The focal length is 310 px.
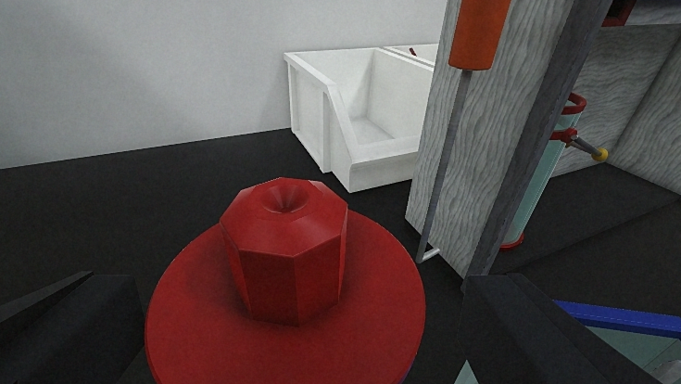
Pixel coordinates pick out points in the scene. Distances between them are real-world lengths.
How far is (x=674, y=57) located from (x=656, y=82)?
0.088ft

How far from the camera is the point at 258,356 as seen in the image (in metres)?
0.054

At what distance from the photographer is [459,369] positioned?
19.4cm

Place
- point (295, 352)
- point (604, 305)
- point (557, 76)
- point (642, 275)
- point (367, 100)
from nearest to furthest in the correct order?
point (295, 352), point (557, 76), point (604, 305), point (642, 275), point (367, 100)

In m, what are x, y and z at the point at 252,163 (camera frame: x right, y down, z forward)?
(-0.114, -0.037, 0.397)

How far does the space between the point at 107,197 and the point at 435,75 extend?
0.350 m

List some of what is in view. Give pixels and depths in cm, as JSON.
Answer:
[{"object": "hook", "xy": [474, 16], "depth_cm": 9.4}]

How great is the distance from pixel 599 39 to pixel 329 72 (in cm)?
31.3

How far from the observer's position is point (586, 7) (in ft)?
0.424

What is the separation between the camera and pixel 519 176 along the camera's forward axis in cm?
17.5

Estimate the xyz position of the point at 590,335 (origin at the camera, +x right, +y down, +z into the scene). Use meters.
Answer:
(0.045, 0.026, 0.056)

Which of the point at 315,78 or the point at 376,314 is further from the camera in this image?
the point at 315,78

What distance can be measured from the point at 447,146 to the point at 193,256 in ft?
0.327

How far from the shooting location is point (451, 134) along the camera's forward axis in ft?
0.398

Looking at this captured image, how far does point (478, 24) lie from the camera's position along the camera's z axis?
9.5 cm

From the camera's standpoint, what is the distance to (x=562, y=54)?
141mm

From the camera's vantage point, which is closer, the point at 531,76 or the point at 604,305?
the point at 531,76

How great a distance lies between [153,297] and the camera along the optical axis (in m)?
0.063
